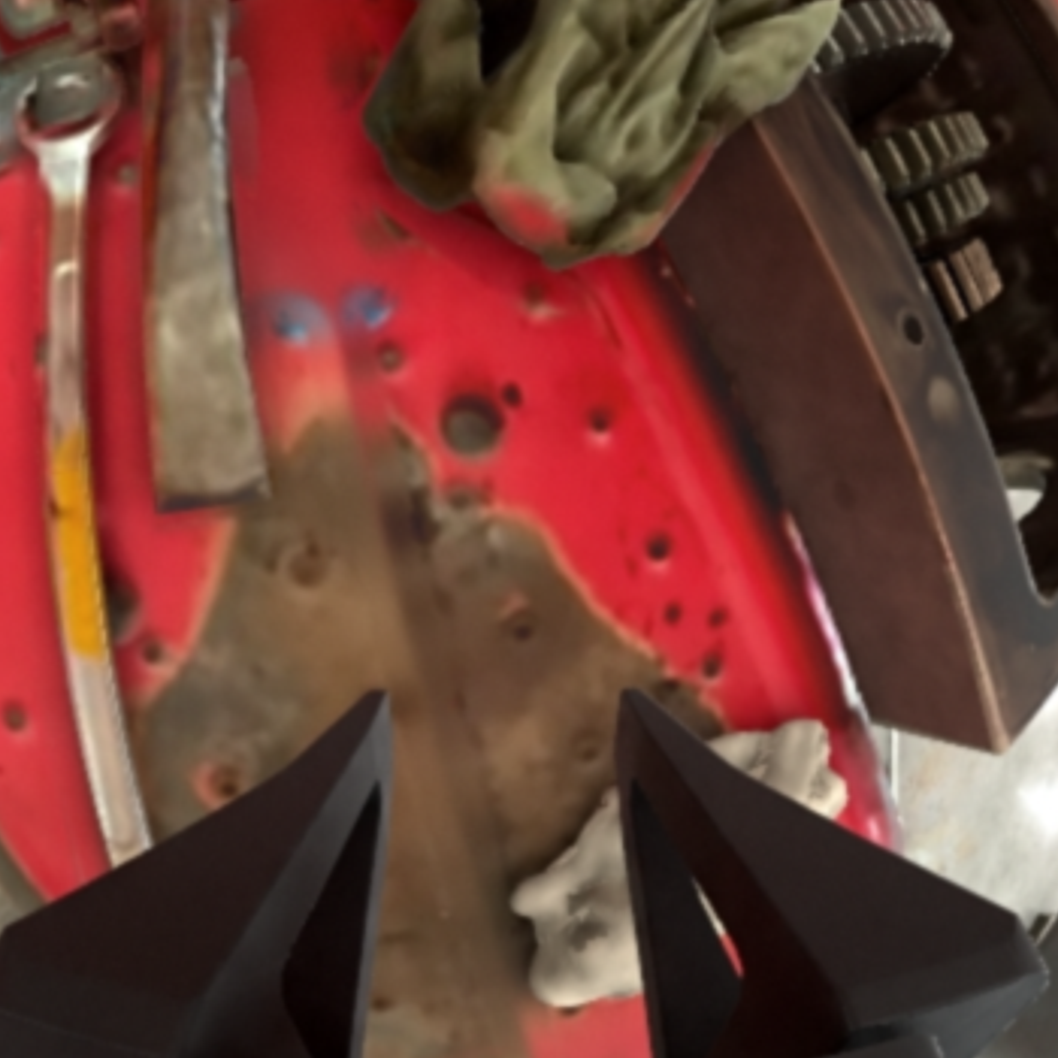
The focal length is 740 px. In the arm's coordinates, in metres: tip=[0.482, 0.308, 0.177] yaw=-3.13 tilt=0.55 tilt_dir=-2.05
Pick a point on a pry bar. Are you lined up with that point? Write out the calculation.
Pry bar: pixel (176, 285)
Going straight down, the gripper lands at: (417, 648)
Gap right in the picture ≈ -0.062 m
Gap up in the picture ≈ 0.089 m
Picture right, in the arm's axes = (cos(yaw), sin(yaw)) = (cos(-3.13), sin(-3.13)) = (-1.000, -0.012)
Picture up, in the arm's axes = (-sin(yaw), cos(yaw)) = (0.012, -1.000)
Move = gap right × picture right + gap up × picture up = -0.062 × (-1.000, -0.012) + 0.089 × (0.012, -1.000) = (0.063, -0.088) m
Target = tip + move = (0.482, 0.308) + (0.063, -0.088) = (0.545, 0.220) m
Length of the move = √(0.063² + (-0.088)²) = 0.108 m
Lined up (within 0.02 m)? 0.108 ≥ 0.02, so no
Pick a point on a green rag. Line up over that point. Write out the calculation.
Green rag: pixel (542, 92)
Going straight down, the gripper lands at: (417, 648)
Gap right in the picture ≈ 0.019 m
Gap up in the picture ≈ 0.130 m
Picture right, in the arm's axes = (cos(yaw), sin(yaw)) = (cos(-3.13), sin(-3.13)) = (-1.000, -0.012)
Picture up, in the arm's axes = (-sin(yaw), cos(yaw)) = (0.012, -1.000)
Move = gap right × picture right + gap up × picture up = 0.019 × (-1.000, -0.012) + 0.130 × (0.012, -1.000) = (-0.017, -0.130) m
Target = tip + move = (0.482, 0.308) + (-0.017, -0.130) = (0.465, 0.178) m
Length of the move = √((-0.017)² + (-0.130)²) = 0.131 m
Lined up before moving (within 0.02 m)? 0.131 ≥ 0.02, so no
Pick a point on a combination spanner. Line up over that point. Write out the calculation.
Combination spanner: pixel (104, 717)
Going straight down, the gripper lands at: (417, 648)
Gap right in the picture ≈ -0.081 m
Gap up in the picture ≈ -0.016 m
Picture right, in the arm's axes = (cos(yaw), sin(yaw)) = (cos(-3.13), sin(-3.13)) = (-1.000, -0.012)
Picture up, in the arm's axes = (-sin(yaw), cos(yaw)) = (0.012, -1.000)
Move = gap right × picture right + gap up × picture up = -0.081 × (-1.000, -0.012) + (-0.016) × (0.012, -1.000) = (0.081, 0.017) m
Target = tip + move = (0.482, 0.308) + (0.081, 0.017) = (0.563, 0.325) m
Length of the move = √(0.081² + 0.017²) = 0.083 m
Lined up before moving (within 0.02 m)? 0.083 ≥ 0.02, so no
